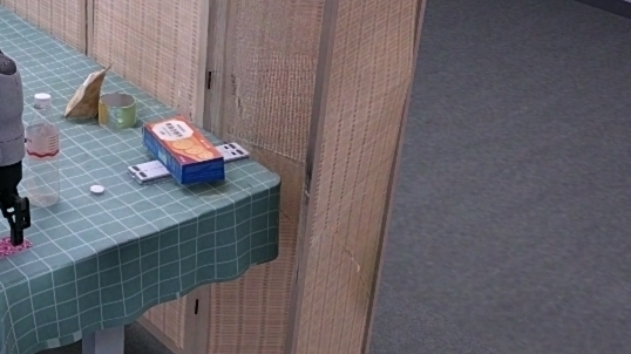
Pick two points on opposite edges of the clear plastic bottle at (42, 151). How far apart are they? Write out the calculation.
Physical size ≈ 19.2 cm
Edges: (42, 110), (42, 206)
Size in the image = 206 − 110 = 96 px
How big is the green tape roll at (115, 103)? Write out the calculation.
Physical size ≈ 8.3 cm
Edges: (98, 110), (135, 110)
Size in the image = 135 − 98 = 37 px
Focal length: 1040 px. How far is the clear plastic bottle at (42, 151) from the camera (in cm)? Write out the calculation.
Distance = focal length × physical size / size in the image = 1040 × 19.2 / 96 = 208.0 cm
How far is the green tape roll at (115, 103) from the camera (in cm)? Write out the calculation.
Distance = focal length × physical size / size in the image = 1040 × 8.3 / 37 = 233.3 cm
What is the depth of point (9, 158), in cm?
177.7
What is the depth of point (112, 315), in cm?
199.3
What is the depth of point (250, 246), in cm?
218.2
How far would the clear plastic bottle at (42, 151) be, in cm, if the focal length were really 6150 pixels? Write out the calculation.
Distance = focal length × physical size / size in the image = 6150 × 19.2 / 96 = 1230.0 cm
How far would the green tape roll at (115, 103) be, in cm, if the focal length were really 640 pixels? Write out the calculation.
Distance = focal length × physical size / size in the image = 640 × 8.3 / 37 = 143.6 cm
